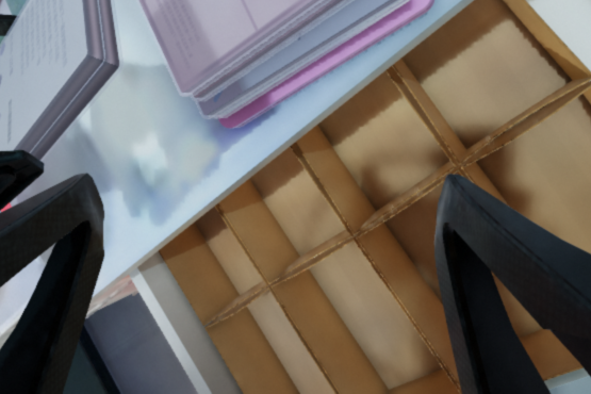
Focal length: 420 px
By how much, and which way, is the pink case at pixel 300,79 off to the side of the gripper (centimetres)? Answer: 1.1 right
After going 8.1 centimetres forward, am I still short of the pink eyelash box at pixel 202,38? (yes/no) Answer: yes
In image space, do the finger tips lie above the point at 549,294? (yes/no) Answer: yes
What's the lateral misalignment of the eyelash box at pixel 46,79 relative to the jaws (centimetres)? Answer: 9.2 left
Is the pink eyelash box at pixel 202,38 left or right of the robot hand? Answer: left
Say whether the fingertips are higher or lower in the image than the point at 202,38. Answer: lower
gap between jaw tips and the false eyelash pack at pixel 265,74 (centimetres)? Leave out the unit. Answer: 17.3
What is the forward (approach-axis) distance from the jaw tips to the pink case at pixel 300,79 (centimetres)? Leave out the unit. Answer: 18.4
